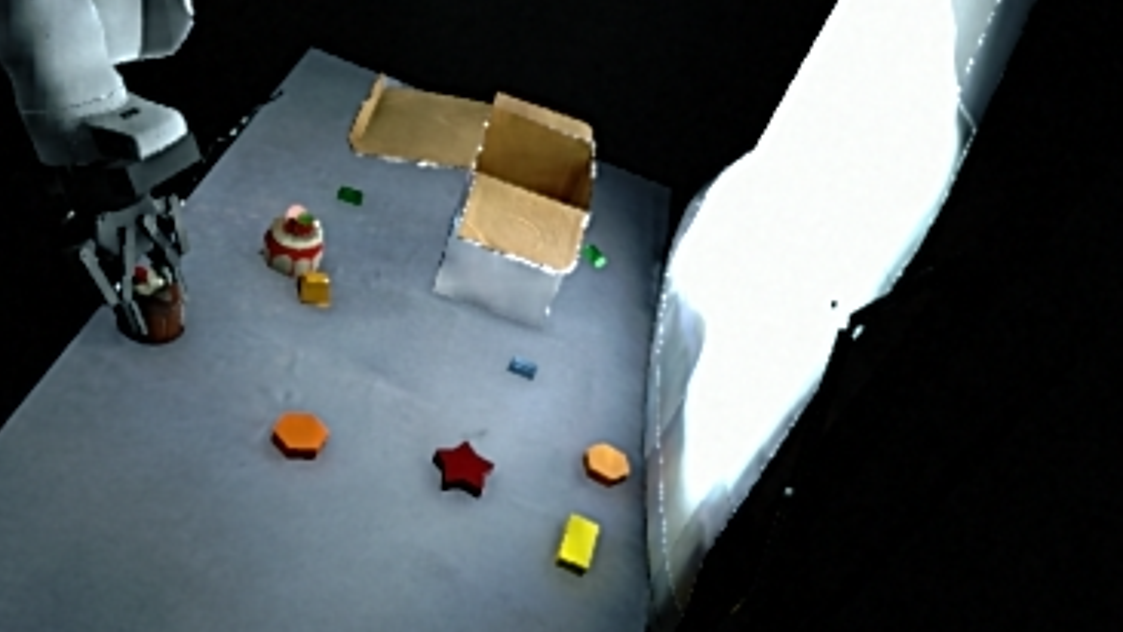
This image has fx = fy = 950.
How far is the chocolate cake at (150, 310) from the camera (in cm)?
91.5
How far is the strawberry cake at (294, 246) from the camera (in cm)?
109.6
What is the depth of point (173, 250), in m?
0.95
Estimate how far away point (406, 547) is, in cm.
86.8
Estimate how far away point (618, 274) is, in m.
1.33
